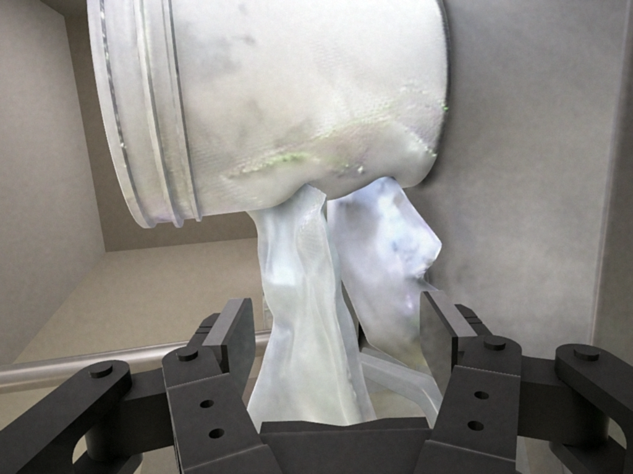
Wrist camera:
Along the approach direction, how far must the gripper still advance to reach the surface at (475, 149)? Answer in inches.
The forward offset of the surface at (475, 149) from the gripper's fingertips along the gripper's pointing direction is 2.8 in.
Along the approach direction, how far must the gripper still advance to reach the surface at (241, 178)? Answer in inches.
The forward offset of the surface at (241, 178) from the gripper's fingertips along the gripper's pointing direction is 3.1 in.
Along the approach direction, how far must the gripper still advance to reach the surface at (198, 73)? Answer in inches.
The forward offset of the surface at (198, 73) from the gripper's fingertips along the gripper's pointing direction is 2.3 in.
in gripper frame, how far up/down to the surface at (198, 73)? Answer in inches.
The up/down offset of the surface at (198, 73) from the tool axis, in the end effector's frame, is 3.4 in up.
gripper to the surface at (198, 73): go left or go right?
To center on the surface at (198, 73), the arm must translate left.
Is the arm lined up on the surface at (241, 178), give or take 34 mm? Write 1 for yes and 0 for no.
0
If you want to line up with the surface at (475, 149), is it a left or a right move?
Relative to the end effector, the surface at (475, 149) falls on the right.
